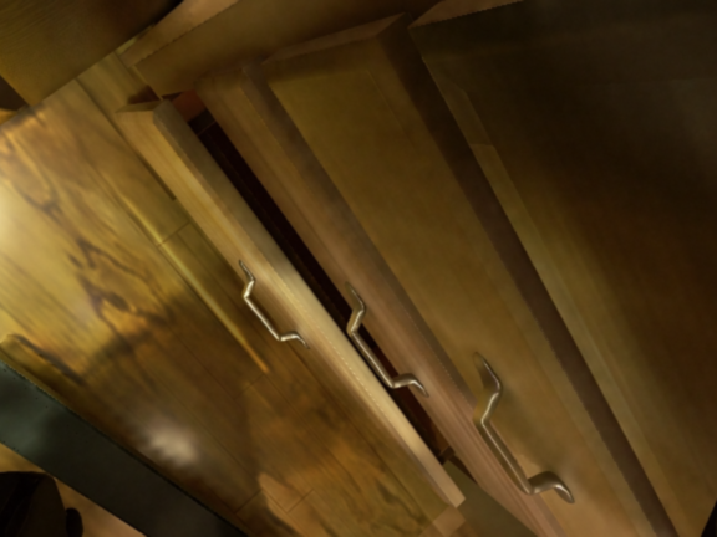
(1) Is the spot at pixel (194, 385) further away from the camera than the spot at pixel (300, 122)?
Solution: Yep
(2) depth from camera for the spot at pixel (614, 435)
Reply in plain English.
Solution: Measured from the camera, the spot at pixel (614, 435) is 29.6 centimetres away.
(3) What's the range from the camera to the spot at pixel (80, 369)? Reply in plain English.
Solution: The camera is separated from the spot at pixel (80, 369) by 85.0 centimetres.
